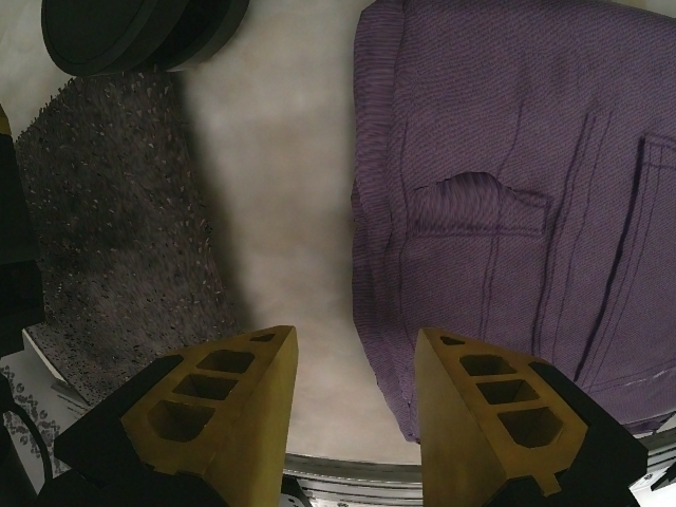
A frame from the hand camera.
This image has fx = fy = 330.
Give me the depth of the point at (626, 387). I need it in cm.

about 12.7 centimeters

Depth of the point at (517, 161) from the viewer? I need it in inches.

about 3.6 inches

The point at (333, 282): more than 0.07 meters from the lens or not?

yes

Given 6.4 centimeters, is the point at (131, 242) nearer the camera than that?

no

